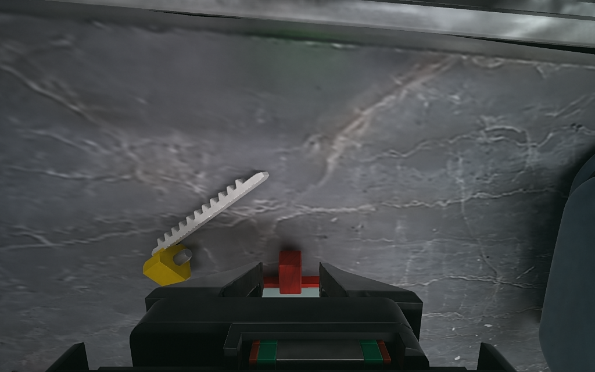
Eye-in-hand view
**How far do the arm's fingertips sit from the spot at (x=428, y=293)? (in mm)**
That's about 112 mm.

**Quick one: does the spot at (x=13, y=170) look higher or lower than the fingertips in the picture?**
The spot at (x=13, y=170) is higher in the picture.

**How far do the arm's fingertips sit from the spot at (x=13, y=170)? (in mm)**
That's about 160 mm.

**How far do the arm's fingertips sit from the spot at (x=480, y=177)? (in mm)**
That's about 118 mm.

